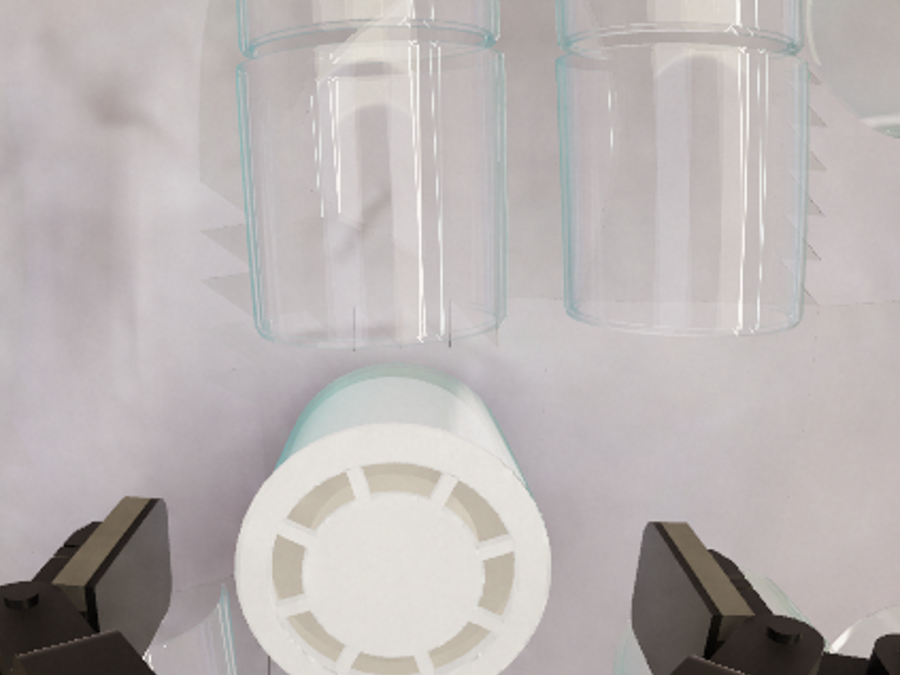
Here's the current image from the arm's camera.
The gripper's remaining advance to be level with the clear plastic casing seen at (856,5) is 3 cm.
Getting the TCP in line with the clear plastic casing seen at (856,5) takes 10 cm right and 11 cm up.
In the wrist camera view, aligning the jaws with the spot at pixel (509,86) takes a move of 3 cm right and 9 cm up.
